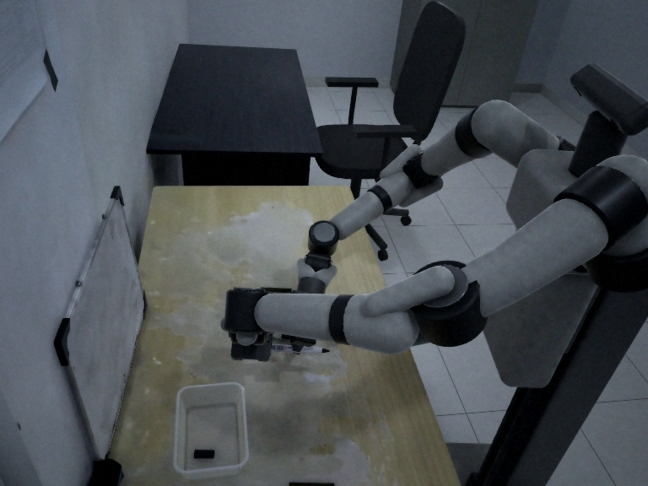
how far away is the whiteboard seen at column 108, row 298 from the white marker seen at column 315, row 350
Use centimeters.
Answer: Around 38.0 centimetres.
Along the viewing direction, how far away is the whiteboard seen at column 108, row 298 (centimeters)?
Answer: That's 92.0 centimetres.
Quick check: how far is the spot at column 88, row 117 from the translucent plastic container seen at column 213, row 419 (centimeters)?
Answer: They're about 63.1 centimetres apart.
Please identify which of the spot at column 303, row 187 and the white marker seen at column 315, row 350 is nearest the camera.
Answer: The white marker seen at column 315, row 350 is closer.
